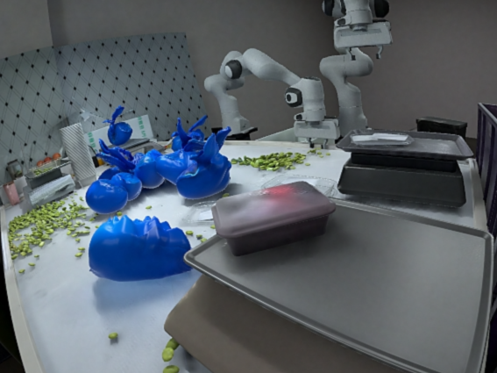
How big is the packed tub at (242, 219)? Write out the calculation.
Physical size ~ 14.8 cm
Edge pixels: (215, 230), (335, 203)
Size in pixels = sqrt((335 - 215)**2 + (230 - 203)**2) = 123 px
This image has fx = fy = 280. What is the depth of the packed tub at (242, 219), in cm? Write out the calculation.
Depth = focal length * physical size / size in pixels = 280 * 14.8 / 123 = 33.7 cm
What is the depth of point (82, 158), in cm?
122.8
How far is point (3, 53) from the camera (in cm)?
114.5
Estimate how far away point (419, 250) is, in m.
0.273
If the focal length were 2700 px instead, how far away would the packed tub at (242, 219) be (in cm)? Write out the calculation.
Depth = focal length * physical size / size in pixels = 2700 * 14.8 / 123 = 324.9 cm
